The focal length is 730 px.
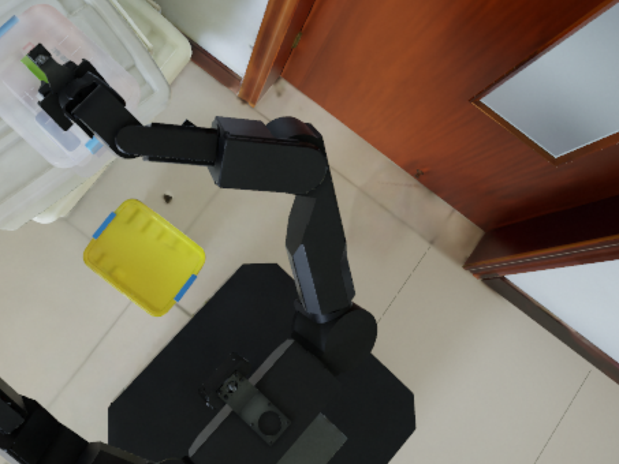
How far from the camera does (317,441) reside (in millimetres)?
1363

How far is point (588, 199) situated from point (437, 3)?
2.005ft

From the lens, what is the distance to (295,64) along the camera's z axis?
204.9cm

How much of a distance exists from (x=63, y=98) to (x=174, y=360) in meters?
0.909

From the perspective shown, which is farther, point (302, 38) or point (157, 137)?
point (302, 38)

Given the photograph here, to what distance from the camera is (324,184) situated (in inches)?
44.93

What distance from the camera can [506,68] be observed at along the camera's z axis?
1.453m

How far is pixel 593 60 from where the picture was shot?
129.2cm

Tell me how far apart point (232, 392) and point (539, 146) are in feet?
2.949

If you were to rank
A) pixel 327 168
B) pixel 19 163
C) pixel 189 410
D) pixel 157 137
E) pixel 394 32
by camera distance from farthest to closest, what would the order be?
pixel 189 410, pixel 394 32, pixel 19 163, pixel 327 168, pixel 157 137

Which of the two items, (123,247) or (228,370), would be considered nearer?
(228,370)

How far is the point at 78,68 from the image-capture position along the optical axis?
1.069 metres

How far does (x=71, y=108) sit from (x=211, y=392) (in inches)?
19.63

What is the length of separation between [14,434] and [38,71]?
2.218ft

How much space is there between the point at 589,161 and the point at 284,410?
83.3 centimetres

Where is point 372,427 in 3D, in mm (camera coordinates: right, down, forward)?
(155, 491, 1880)

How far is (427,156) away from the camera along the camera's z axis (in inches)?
80.20

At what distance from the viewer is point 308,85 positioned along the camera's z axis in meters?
2.120

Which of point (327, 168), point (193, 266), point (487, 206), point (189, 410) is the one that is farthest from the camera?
point (487, 206)

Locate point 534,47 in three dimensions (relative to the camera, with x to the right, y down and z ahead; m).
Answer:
(0.409, -0.338, 1.340)

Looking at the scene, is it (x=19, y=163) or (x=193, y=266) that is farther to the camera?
(x=193, y=266)

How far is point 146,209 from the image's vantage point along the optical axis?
1.901 meters

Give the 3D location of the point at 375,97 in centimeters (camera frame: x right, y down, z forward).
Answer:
(17.2, -35.6, 191.9)
